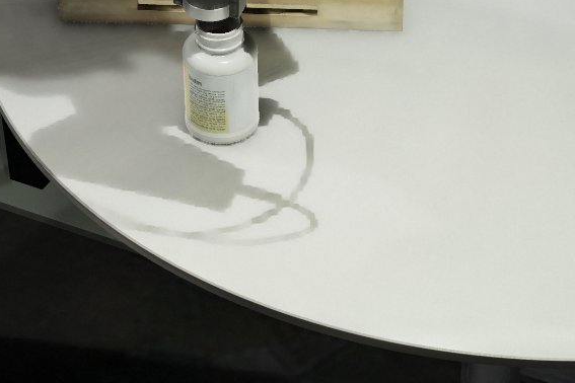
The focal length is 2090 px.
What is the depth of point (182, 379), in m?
2.88
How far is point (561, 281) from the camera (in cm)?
146.1
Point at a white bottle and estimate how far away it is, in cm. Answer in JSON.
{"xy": [217, 103], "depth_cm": 156.8}
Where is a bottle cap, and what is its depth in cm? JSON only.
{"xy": [213, 4], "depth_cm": 153.5}
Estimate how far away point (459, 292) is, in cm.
145.6
